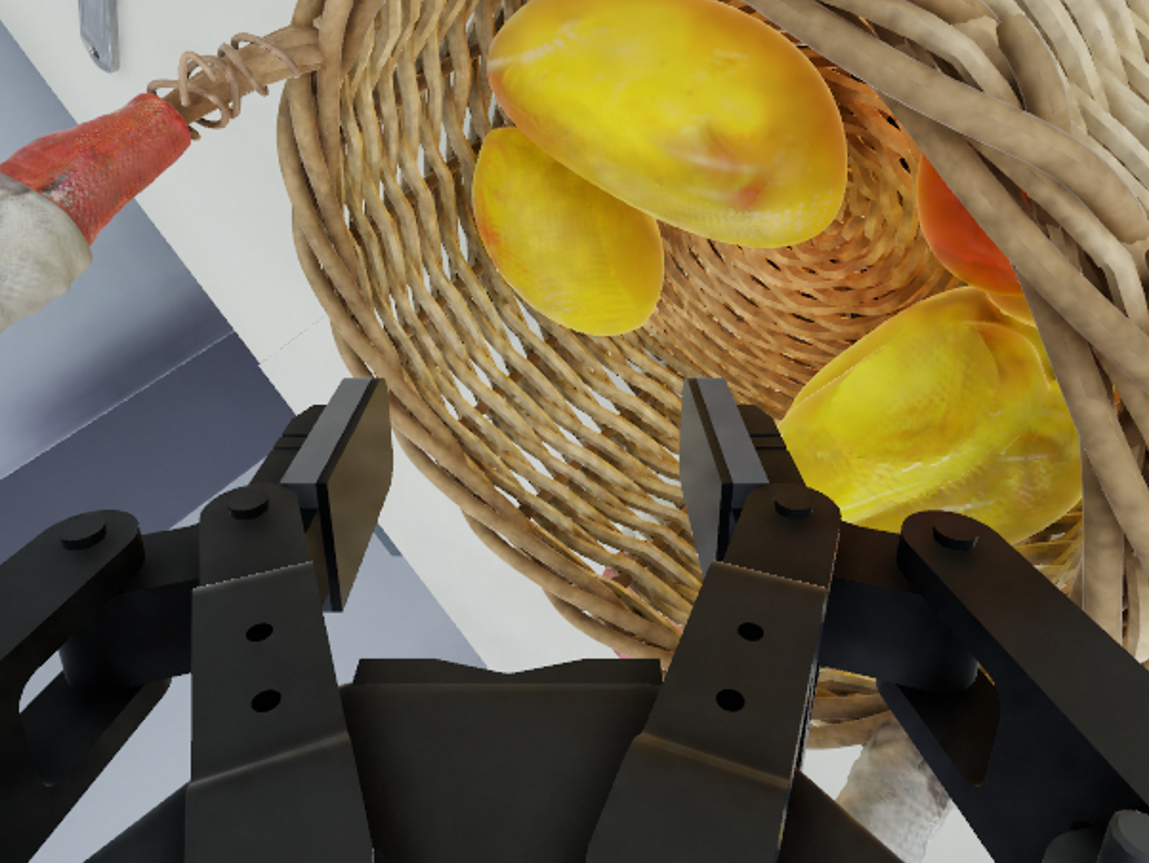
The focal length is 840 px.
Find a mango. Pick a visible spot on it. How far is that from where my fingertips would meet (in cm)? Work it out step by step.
Where the fingertips would meet: pixel (534, 433), depth ~ 15.1 cm
Mango: pixel (716, 107), depth ~ 18.0 cm
Forward = object depth - fingertip depth = 18.0 - 15.1 = 2.9 cm
Right of the fingertips ~ 3.8 cm
Down from the fingertips ~ -6.5 cm
Distance = sqrt(forward**2 + right**2 + down**2) = sqrt(2.9**2 + 3.8**2 + (-6.5)**2) = 8.1 cm
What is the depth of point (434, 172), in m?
0.250
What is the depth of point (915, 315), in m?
0.194
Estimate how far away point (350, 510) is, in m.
0.128
